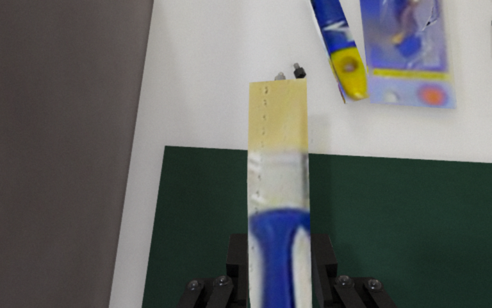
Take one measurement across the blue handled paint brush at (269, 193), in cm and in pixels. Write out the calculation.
Actual size: about 2.8 cm
Endpoints: (247, 194), (309, 193)
Apparent size = sqrt((309 - 247)^2 + (194 - 193)^2) = 62 px
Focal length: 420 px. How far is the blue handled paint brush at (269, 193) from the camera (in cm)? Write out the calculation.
Depth = focal length * actual size / apparent size = 420 * 2.8 / 62 = 19.0 cm
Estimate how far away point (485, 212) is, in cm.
23.5
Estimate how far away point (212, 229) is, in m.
0.233
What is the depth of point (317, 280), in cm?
16.0
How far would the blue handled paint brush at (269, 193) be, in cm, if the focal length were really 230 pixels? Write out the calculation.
Depth = focal length * actual size / apparent size = 230 * 2.8 / 62 = 10.4 cm
